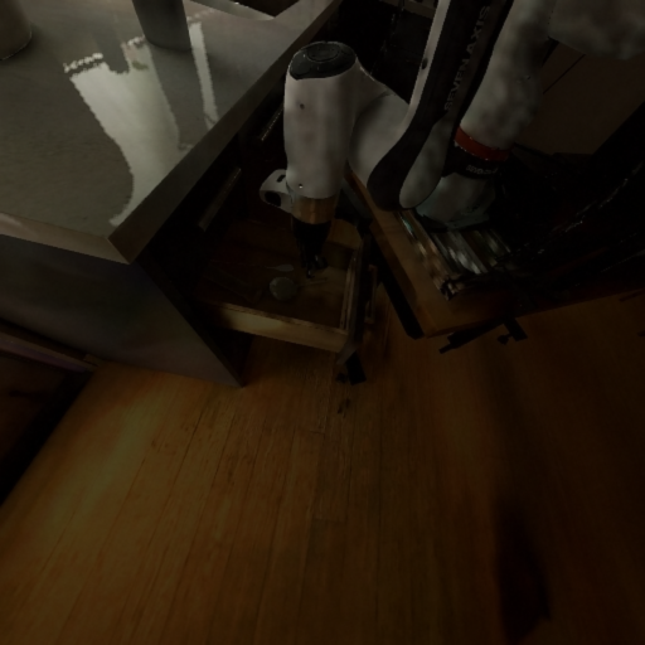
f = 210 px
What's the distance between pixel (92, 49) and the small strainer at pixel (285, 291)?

~51.2cm

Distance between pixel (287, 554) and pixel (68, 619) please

Roughly 64.6cm in a straight line.

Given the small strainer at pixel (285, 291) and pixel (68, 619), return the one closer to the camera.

Going with the small strainer at pixel (285, 291).

